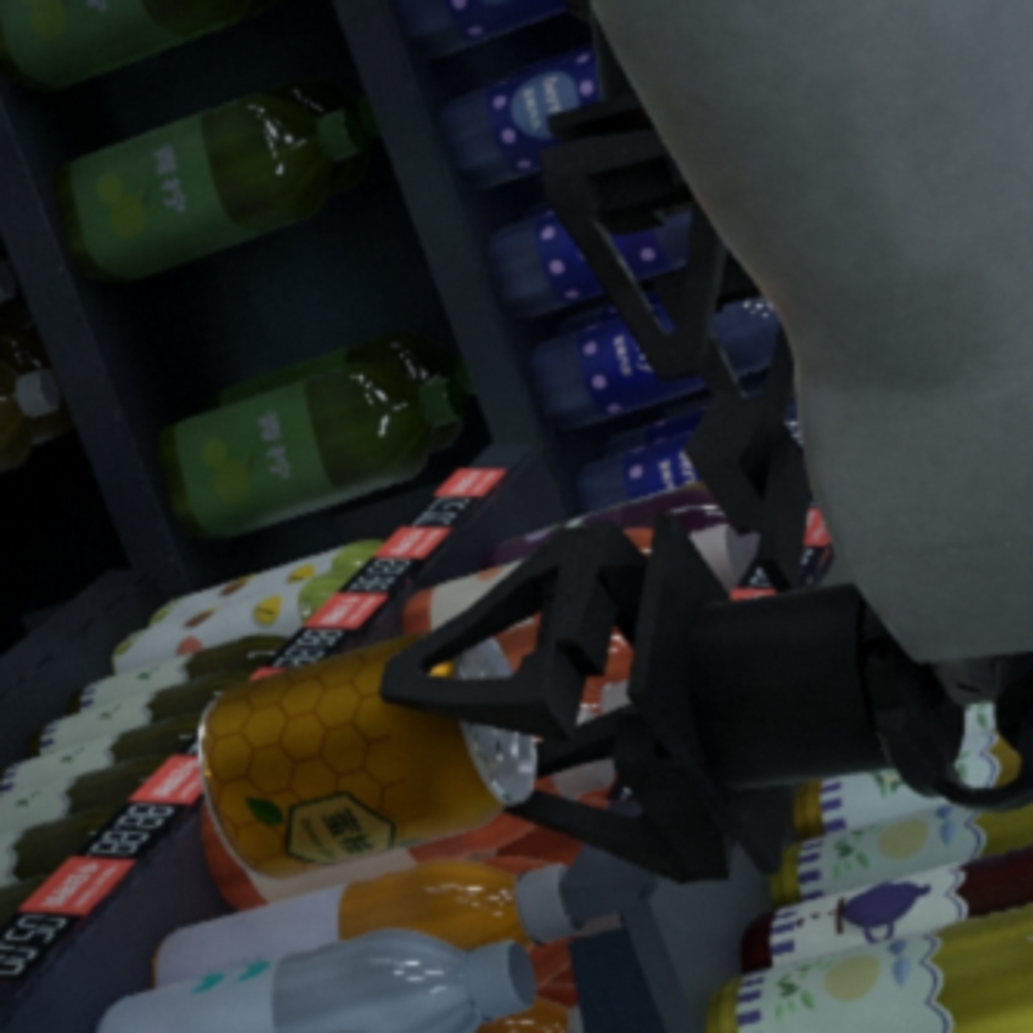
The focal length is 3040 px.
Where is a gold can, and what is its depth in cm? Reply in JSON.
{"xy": [283, 801], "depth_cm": 94.9}
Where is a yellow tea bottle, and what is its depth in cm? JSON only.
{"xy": [1006, 981], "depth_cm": 108.7}
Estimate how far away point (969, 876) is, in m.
1.167
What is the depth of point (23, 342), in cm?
235.2
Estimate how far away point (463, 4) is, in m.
2.076
